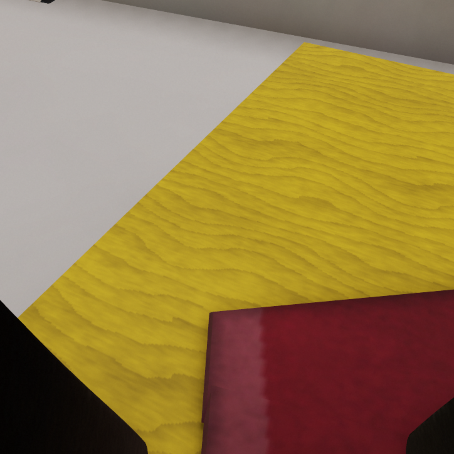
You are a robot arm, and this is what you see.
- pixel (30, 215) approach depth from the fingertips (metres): 0.216
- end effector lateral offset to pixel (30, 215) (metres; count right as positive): -0.125
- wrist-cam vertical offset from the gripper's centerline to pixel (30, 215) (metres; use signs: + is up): +0.003
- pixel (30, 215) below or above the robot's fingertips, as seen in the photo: above
